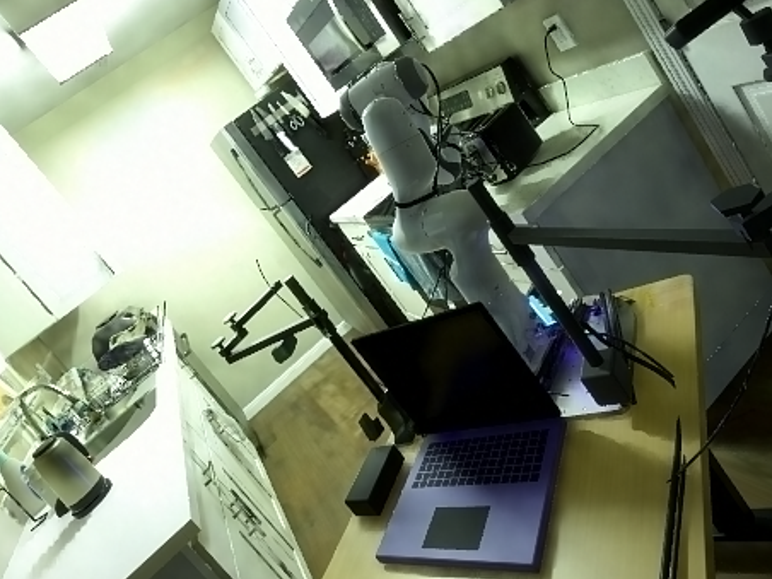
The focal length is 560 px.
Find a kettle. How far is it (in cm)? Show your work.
Location: (69, 455)
Edge pixels: (46, 440), (98, 505)
Span in pixels = √((98 - 46)² + (505 - 440)²) = 83 px
Physical span ≈ 24.7 cm
Distance = focal length · physical span / span in pixels = 560 · 24.7 / 83 = 166.7 cm
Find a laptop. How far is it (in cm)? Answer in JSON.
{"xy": [480, 421], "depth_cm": 112.7}
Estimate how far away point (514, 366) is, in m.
1.008
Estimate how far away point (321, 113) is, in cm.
318.0
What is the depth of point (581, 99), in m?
1.984
